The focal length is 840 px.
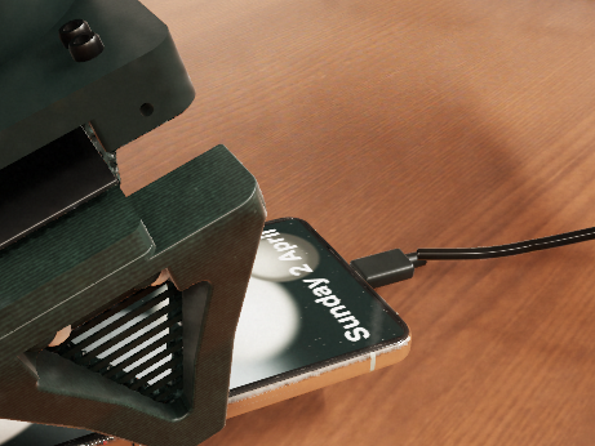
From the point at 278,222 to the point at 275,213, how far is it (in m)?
0.06

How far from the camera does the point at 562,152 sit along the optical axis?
1.279ft

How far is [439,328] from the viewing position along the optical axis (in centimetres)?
27.8

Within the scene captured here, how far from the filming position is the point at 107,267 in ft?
0.45

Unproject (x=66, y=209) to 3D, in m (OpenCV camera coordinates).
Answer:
(-0.040, -0.002, 0.143)

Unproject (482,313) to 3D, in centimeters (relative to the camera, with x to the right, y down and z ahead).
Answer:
(6.2, 3.1, 28.5)

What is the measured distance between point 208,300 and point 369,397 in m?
0.10

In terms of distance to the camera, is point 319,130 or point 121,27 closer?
point 121,27

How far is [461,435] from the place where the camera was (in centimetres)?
23.8

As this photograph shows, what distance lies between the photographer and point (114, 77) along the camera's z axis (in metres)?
0.13

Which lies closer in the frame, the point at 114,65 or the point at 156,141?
the point at 114,65

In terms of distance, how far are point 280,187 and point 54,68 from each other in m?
0.22

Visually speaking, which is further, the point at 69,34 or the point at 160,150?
the point at 160,150

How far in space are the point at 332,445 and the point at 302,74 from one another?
0.27 meters

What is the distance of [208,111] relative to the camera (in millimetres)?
421

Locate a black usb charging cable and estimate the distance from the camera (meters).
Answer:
(553,241), 0.258 meters

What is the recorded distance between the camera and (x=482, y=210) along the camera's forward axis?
1.127 ft

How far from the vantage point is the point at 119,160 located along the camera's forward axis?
374mm
